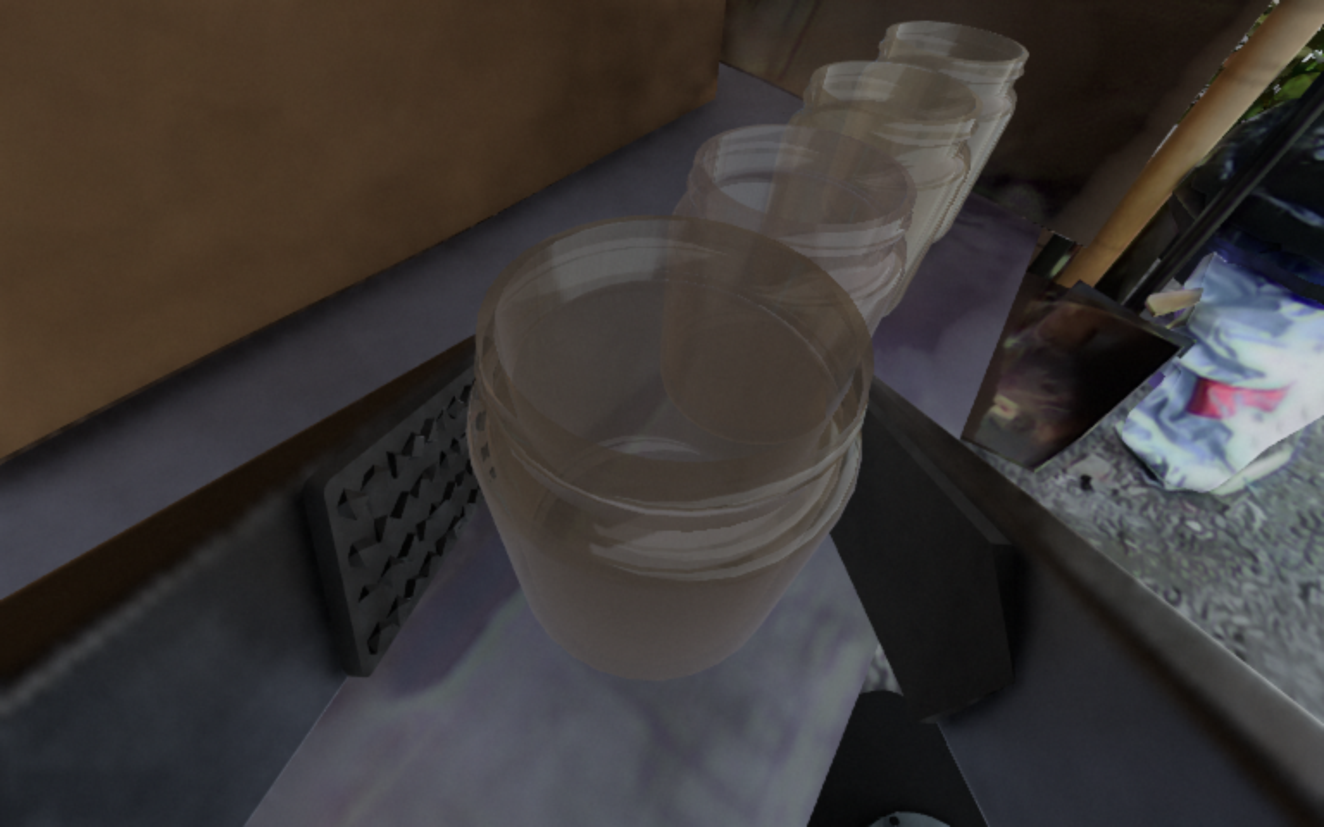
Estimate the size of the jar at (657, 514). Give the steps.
Physical span ≈ 7.8 cm
Opposite edges: (642, 678), (687, 217)
Apparent span = √((687 - 642)² + (678 - 217)²) = 463 px
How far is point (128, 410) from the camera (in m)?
0.15
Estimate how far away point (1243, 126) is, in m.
1.02
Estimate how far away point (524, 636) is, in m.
0.12
